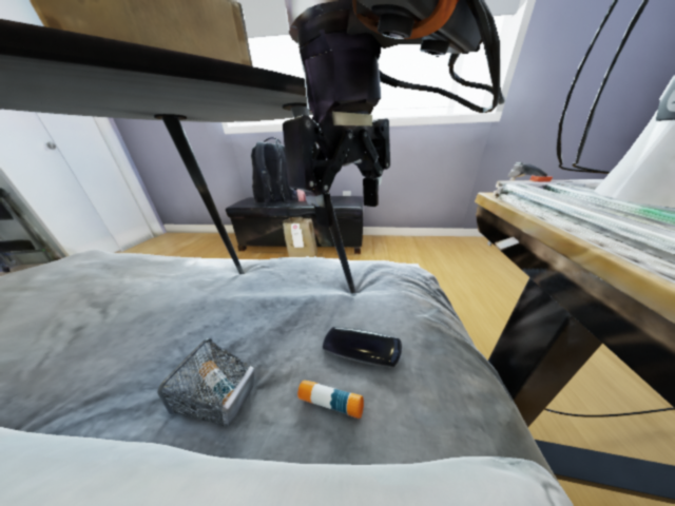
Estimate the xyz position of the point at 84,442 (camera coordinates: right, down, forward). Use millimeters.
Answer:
(-237, 178, 187)

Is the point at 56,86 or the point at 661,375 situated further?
the point at 56,86

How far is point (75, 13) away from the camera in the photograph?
0.743 feet

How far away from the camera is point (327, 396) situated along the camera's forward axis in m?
0.302

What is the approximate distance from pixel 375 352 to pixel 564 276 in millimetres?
314

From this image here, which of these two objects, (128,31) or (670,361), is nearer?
(670,361)

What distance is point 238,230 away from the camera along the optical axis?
186.4 centimetres

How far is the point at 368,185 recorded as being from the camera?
273 mm

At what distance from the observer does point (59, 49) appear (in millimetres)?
176

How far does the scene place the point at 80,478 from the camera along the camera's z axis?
0.481 feet

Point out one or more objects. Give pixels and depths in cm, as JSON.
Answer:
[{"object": "paper bag", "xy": [302, 229], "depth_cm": 156.6}, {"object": "backpack", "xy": [263, 156], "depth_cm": 173.0}, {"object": "black glasses case", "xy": [381, 351], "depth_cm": 35.7}, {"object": "container", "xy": [242, 395], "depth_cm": 33.9}, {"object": "glue stick", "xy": [351, 403], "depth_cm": 28.6}]

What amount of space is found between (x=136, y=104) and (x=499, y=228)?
755mm

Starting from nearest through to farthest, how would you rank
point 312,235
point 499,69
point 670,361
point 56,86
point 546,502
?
point 546,502
point 499,69
point 670,361
point 56,86
point 312,235

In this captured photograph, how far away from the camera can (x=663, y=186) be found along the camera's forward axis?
0.218m

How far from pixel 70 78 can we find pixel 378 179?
0.364 meters

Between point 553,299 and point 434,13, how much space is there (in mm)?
417

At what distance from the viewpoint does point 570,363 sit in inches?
13.05

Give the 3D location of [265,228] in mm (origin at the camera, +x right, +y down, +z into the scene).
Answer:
(-663, -228, 1827)
